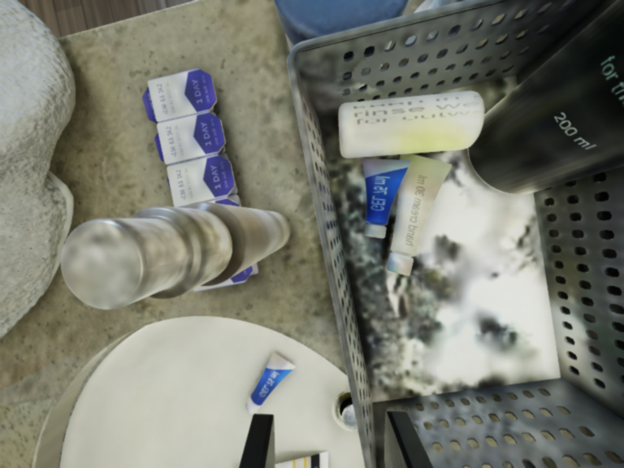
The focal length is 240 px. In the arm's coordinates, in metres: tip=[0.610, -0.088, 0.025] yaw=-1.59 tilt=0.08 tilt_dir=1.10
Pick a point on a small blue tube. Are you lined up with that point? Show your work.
Small blue tube: at (390, 171)
Where the gripper would land: (329, 320)
Gap right in the image ≈ 0.038 m
Gap up in the image ≈ 0.105 m
Image right, in the arm's axes = (cos(yaw), sin(yaw)) = (cos(-1.59), sin(-1.59)) = (-0.019, -1.000)
Image up, in the arm's axes = (-sin(yaw), cos(yaw)) = (1.000, -0.019)
Move = gap right · image right + gap up · image up = 0.038 · (-0.019, -1.000) + 0.105 · (1.000, -0.019) = (0.104, -0.040) m
New position = tip + move = (0.610, -0.088) + (0.104, -0.040) = (0.714, -0.128) m
Length of the move = √(0.104² + (-0.040)²) = 0.111 m
Lined up (within 0.02 m)? 0.111 ≥ 0.02, so no
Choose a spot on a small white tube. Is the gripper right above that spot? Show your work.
Small white tube: at (414, 201)
Where the gripper would land: (329, 320)
Gap right in the image ≈ 0.052 m
Gap up in the image ≈ 0.085 m
Image right, in the arm's axes = (cos(yaw), sin(yaw)) = (cos(-1.59), sin(-1.59)) = (-0.019, -1.000)
Image up, in the arm's axes = (-sin(yaw), cos(yaw)) = (1.000, -0.019)
Move = gap right · image right + gap up · image up = 0.052 · (-0.019, -1.000) + 0.085 · (1.000, -0.019) = (0.084, -0.054) m
New position = tip + move = (0.610, -0.088) + (0.084, -0.054) = (0.694, -0.142) m
Length of the move = √(0.084² + (-0.054)²) = 0.100 m
Lined up (within 0.02 m)? 0.100 ≥ 0.02, so no
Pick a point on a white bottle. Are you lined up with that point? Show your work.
White bottle: at (379, 131)
Where the gripper would land: (329, 320)
Gap right in the image ≈ 0.026 m
Gap up in the image ≈ 0.123 m
Image right, in the arm's axes = (cos(yaw), sin(yaw)) = (cos(-1.59), sin(-1.59)) = (-0.019, -1.000)
Image up, in the arm's axes = (-sin(yaw), cos(yaw)) = (1.000, -0.019)
Move = gap right · image right + gap up · image up = 0.026 · (-0.019, -1.000) + 0.123 · (1.000, -0.019) = (0.123, -0.028) m
New position = tip + move = (0.610, -0.088) + (0.123, -0.028) = (0.733, -0.116) m
Length of the move = √(0.123² + (-0.028)²) = 0.126 m
Lined up (within 0.02 m)? 0.126 ≥ 0.02, so no
